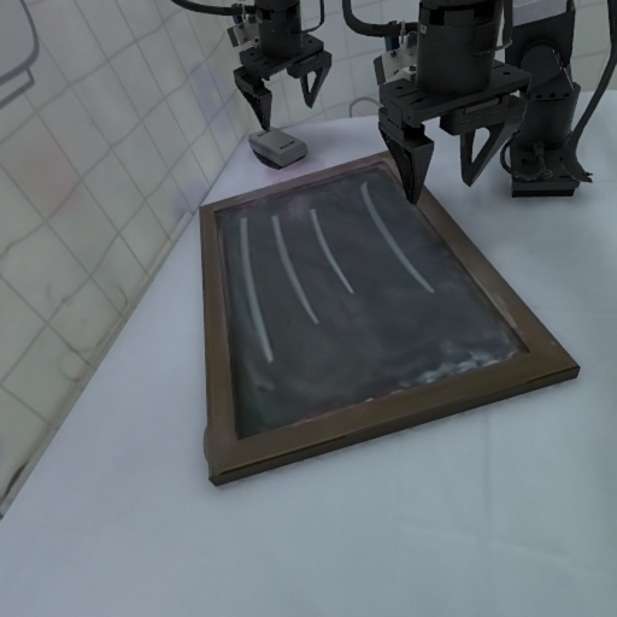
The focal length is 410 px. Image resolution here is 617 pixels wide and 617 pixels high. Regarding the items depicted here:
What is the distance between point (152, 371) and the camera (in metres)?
0.413

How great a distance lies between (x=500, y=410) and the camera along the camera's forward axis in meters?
0.315

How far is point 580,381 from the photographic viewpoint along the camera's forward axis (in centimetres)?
31.8

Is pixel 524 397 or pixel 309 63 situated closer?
pixel 524 397

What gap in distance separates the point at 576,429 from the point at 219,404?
27.5 cm

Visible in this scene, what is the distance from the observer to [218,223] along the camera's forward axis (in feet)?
1.813

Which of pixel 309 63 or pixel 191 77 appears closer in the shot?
pixel 309 63

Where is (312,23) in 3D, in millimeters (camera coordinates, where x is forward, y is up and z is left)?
(699, 488, -7)

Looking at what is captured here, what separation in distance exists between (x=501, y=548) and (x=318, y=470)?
0.129 metres

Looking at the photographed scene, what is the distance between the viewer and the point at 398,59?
0.380 meters

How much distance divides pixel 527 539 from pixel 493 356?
13.2 centimetres

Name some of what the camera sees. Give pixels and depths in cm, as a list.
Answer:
- grey chalkboard eraser [283,147]: 64.1 cm
- brown framed chalkboard [432,333]: 36.2 cm

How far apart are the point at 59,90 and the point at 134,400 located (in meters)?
0.322

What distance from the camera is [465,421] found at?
31.5 centimetres

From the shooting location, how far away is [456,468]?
29.3 cm

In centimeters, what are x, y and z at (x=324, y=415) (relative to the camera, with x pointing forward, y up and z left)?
(32.4, -8.4, -1.3)

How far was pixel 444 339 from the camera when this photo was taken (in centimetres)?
35.5

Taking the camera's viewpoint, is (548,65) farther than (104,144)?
No
